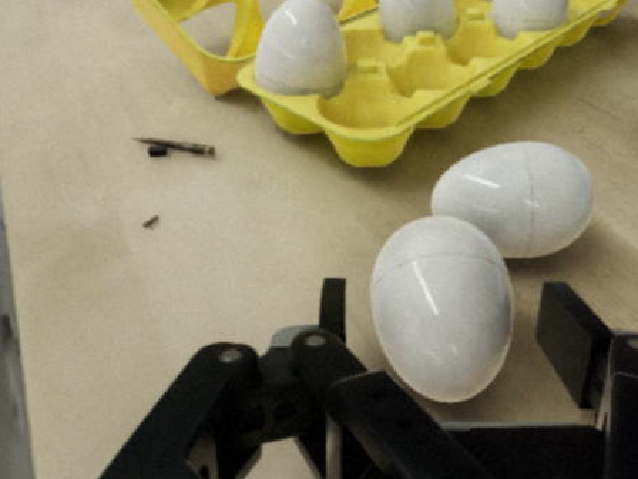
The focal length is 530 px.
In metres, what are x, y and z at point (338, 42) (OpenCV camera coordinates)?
(0.009, -0.093, 0.249)

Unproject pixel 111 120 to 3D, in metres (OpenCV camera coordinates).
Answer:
(-0.111, -0.064, 0.299)

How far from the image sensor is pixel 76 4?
0.424 meters

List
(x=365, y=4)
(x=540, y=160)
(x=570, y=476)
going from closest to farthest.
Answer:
1. (x=570, y=476)
2. (x=540, y=160)
3. (x=365, y=4)

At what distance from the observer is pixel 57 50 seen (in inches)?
14.36

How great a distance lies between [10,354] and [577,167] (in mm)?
1453

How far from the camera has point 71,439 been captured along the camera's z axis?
165mm

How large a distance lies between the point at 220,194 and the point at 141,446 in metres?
0.168

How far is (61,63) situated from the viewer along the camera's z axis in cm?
35.1

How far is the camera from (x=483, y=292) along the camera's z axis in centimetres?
14.5

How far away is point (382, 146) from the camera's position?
23.1 cm

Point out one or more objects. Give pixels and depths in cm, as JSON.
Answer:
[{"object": "yellow egg tray", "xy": [430, 80], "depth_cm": 28.5}]

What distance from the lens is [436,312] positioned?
0.468 feet

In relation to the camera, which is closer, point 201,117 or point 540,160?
point 540,160

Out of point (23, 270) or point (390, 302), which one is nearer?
point (390, 302)

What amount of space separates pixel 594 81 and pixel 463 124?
0.341 feet

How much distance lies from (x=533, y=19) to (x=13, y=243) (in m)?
0.283

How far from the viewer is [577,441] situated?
9.1 centimetres
